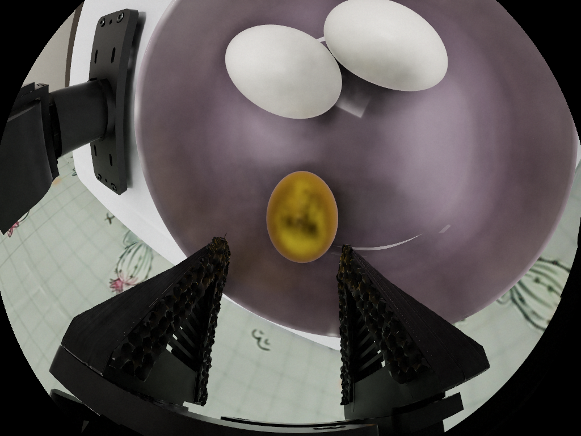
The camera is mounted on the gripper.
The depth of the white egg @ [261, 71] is 2.6 inches.
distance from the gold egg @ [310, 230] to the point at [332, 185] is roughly 1.7 inches
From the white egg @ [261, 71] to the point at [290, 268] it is 5.0 inches.
